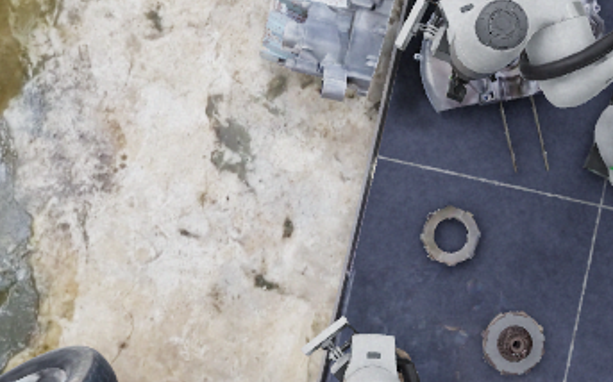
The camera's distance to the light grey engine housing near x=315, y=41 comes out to 1.90 metres.
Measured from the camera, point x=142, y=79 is 2.06 metres away.
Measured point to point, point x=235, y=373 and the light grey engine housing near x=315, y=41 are 0.63 metres apart.
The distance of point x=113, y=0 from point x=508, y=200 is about 0.82 metres.
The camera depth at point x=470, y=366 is 1.86 metres.
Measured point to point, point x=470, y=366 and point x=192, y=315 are 0.53 metres apart.
